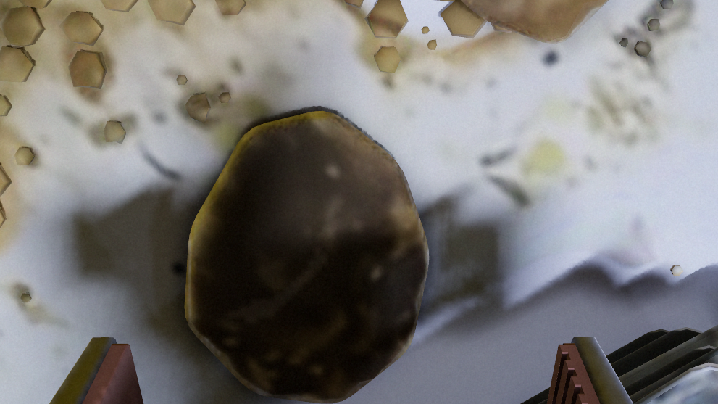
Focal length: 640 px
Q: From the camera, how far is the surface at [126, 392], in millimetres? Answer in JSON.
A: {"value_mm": 118}
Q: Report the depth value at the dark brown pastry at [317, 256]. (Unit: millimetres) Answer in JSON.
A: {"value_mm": 193}
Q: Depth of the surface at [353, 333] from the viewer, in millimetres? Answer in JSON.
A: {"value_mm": 198}
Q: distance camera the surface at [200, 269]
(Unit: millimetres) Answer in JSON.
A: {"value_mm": 196}
